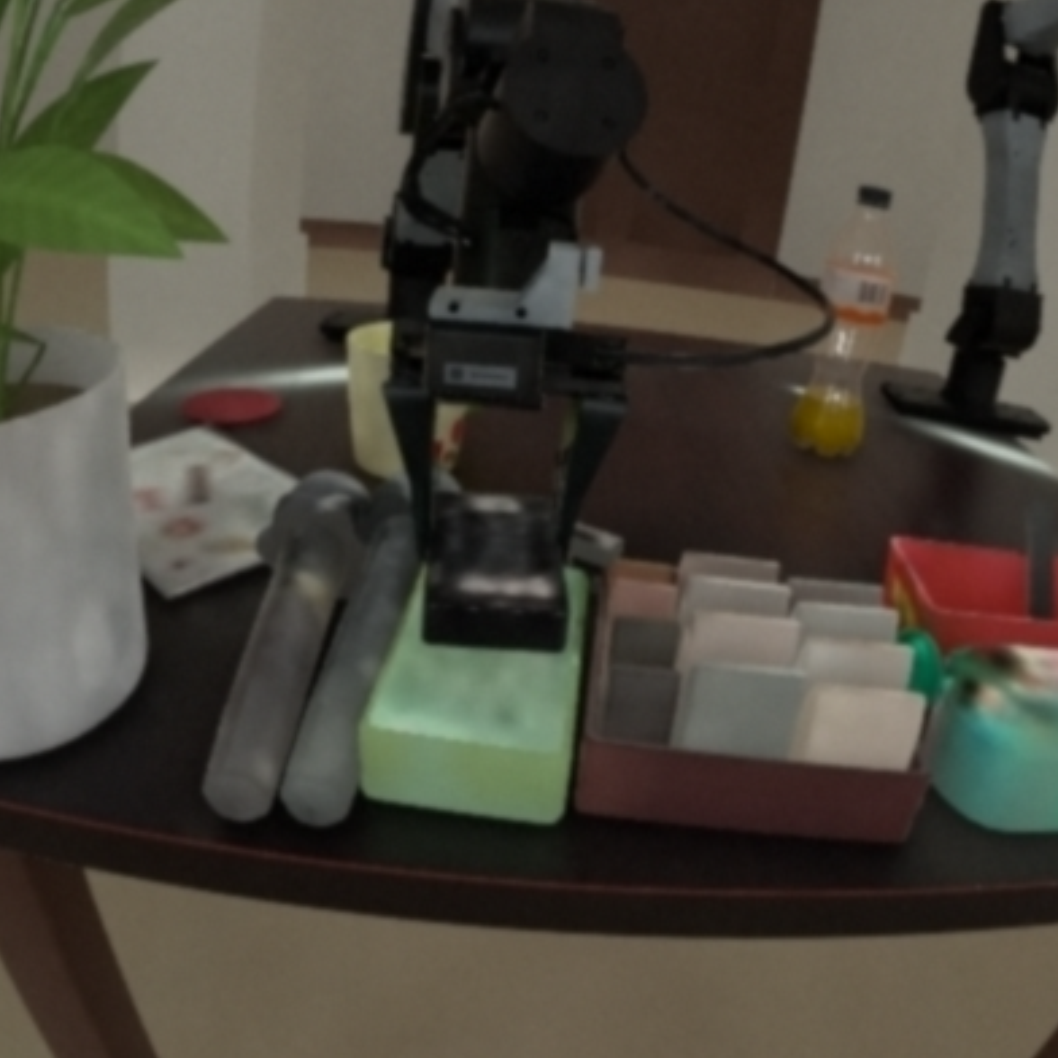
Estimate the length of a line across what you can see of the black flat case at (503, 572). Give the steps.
Real span ≈ 5.6 cm
Endpoints: (426, 567), (563, 576)
Span in the image = √((563 - 426)² + (576 - 567)²) = 137 px
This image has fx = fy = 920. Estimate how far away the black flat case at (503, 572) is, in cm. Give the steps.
Depth = focal length × real span / span in the image = 920 × 5.6 / 137 = 37.6 cm
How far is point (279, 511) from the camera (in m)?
0.46
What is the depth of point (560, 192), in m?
0.36
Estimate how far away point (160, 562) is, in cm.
48.4
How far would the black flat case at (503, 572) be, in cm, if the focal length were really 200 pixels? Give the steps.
Depth = focal length × real span / span in the image = 200 × 5.6 / 137 = 8.2 cm
